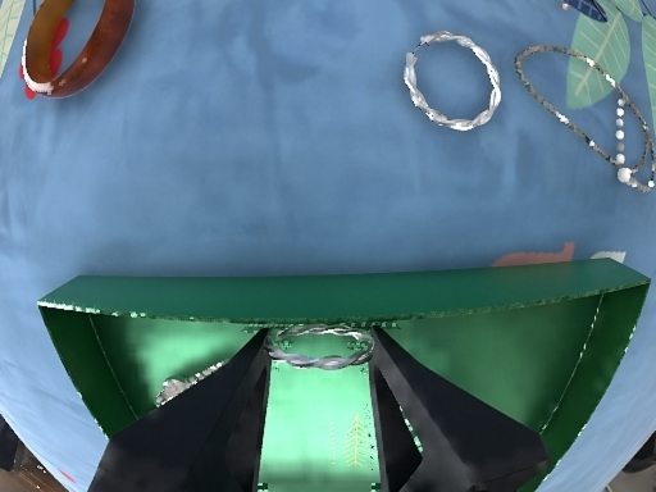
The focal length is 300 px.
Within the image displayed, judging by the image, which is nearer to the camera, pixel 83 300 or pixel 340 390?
pixel 83 300

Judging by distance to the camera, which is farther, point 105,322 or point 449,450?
point 105,322

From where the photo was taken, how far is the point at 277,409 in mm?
140

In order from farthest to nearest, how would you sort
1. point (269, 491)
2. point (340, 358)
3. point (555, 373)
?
point (269, 491) > point (555, 373) > point (340, 358)

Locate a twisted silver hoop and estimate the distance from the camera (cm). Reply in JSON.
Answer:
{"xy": [359, 333], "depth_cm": 11.3}

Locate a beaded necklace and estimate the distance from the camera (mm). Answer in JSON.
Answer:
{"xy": [628, 180], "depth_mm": 98}

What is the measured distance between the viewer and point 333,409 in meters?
0.140

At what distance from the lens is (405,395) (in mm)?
66

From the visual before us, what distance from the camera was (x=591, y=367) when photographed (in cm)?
12.2

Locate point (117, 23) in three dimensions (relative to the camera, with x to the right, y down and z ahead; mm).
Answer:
(-88, -93, 76)

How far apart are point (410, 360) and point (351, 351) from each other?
0.055 meters

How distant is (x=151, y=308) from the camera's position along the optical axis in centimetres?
9.3

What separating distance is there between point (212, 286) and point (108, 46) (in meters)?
0.115

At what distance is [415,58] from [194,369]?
17.4 centimetres

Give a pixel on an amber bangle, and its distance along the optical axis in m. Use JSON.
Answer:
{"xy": [108, 46], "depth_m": 0.080}

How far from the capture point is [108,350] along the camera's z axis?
0.134 m

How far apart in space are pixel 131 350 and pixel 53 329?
47mm

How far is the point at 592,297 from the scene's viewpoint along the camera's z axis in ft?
0.397

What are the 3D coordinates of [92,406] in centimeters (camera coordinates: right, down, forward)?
(-13.4, 9.2, 11.4)

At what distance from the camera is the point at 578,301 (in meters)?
0.122
